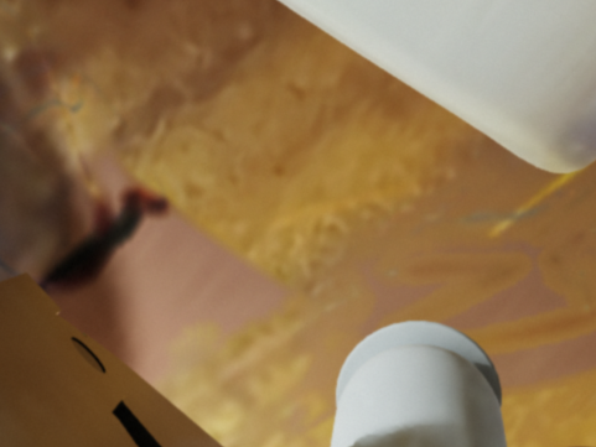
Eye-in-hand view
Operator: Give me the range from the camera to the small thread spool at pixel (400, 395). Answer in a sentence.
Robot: In camera coordinates, the small thread spool at pixel (400, 395) has a depth of 6.7 inches.
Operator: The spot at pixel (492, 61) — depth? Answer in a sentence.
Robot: In camera coordinates, the spot at pixel (492, 61) has a depth of 6.1 inches.
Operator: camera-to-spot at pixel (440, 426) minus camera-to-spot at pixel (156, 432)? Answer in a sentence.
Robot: Measured from the camera, the spot at pixel (440, 426) sits behind the spot at pixel (156, 432) by 1.0 inches.
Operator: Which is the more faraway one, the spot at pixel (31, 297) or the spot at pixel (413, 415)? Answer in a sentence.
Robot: For the spot at pixel (31, 297) versus the spot at pixel (413, 415), the deeper object is the spot at pixel (413, 415).
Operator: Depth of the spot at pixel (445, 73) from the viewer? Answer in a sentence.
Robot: The picture puts the spot at pixel (445, 73) at a depth of 6.1 inches.
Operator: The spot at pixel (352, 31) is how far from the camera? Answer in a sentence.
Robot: The range from the camera to the spot at pixel (352, 31) is 6.1 inches.
